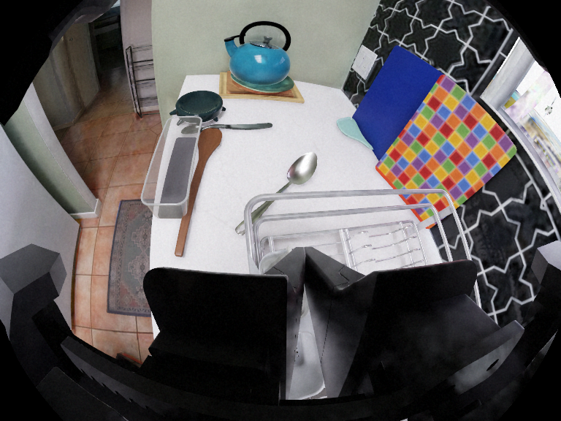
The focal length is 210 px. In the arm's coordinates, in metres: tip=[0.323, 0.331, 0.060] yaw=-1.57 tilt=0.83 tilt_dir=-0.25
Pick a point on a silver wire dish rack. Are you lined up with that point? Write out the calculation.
Silver wire dish rack: pixel (258, 252)
Spot straight below the gripper: (264, 293)
Offset right in the picture ≈ -0.008 m
Offset up in the picture ≈ 0.053 m
Picture right, in the arm's axes = (cos(yaw), sin(yaw)) = (cos(-1.57), sin(-1.57)) = (0.001, -1.000)
Picture up, in the arm's axes = (-sin(yaw), cos(yaw)) = (1.000, 0.001)
Move = offset right × picture right + offset up × picture up = -0.008 × (0.001, -1.000) + 0.053 × (1.000, 0.001) = (0.053, 0.008) m
Target = tip + move = (0.323, 0.331) + (0.053, 0.008) = (0.376, 0.339) m
Length of the move = √(0.053² + 0.008²) = 0.054 m
Lined up (within 0.02 m)? 0.054 ≥ 0.02, so no
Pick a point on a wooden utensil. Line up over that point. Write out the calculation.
Wooden utensil: pixel (207, 136)
Spot straight below the gripper: (264, 293)
Offset right in the picture ≈ -0.143 m
Offset up in the picture ≈ 0.336 m
Picture right, in the arm's axes = (cos(yaw), sin(yaw)) = (cos(-1.57), sin(-1.57)) = (0.001, -1.000)
Picture up, in the arm's axes = (-sin(yaw), cos(yaw)) = (1.000, 0.001)
Move = offset right × picture right + offset up × picture up = -0.143 × (0.001, -1.000) + 0.336 × (1.000, 0.001) = (0.336, 0.143) m
Target = tip + move = (0.323, 0.331) + (0.336, 0.143) = (0.659, 0.474) m
Length of the move = √(0.336² + 0.143²) = 0.365 m
Lined up before moving (within 0.02 m)? 0.365 ≥ 0.02, so no
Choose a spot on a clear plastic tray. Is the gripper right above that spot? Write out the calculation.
Clear plastic tray: pixel (158, 192)
Spot straight below the gripper: (264, 293)
Offset right in the picture ≈ -0.198 m
Offset up in the picture ≈ 0.166 m
Picture right, in the arm's axes = (cos(yaw), sin(yaw)) = (cos(-1.57), sin(-1.57)) = (0.001, -1.000)
Picture up, in the arm's axes = (-sin(yaw), cos(yaw)) = (1.000, 0.001)
Move = offset right × picture right + offset up × picture up = -0.198 × (0.001, -1.000) + 0.166 × (1.000, 0.001) = (0.166, 0.198) m
Target = tip + move = (0.323, 0.331) + (0.166, 0.198) = (0.489, 0.529) m
Length of the move = √(0.166² + 0.198²) = 0.258 m
Lined up (within 0.02 m)? 0.258 ≥ 0.02, so no
